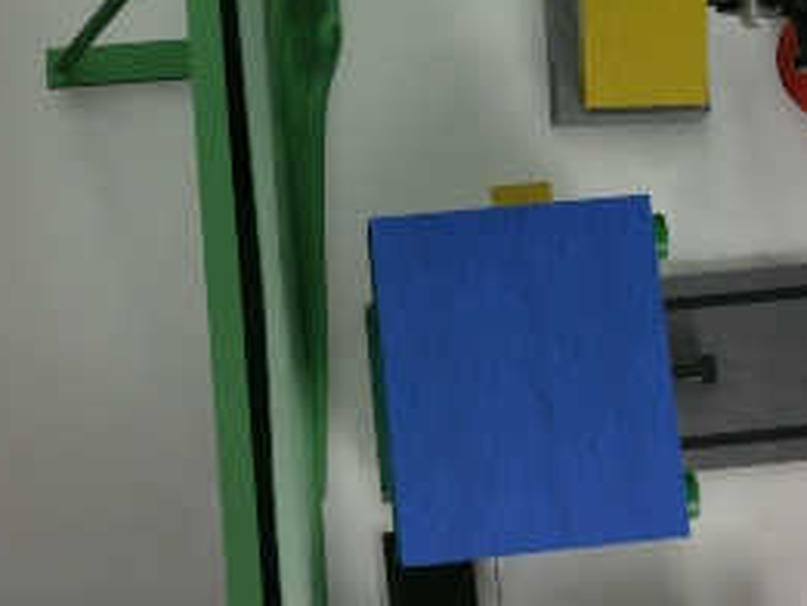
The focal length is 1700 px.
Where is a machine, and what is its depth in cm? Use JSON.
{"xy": [477, 375], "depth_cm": 105.9}
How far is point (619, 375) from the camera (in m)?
1.065
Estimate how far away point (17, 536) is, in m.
1.255
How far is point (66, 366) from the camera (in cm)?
127.9
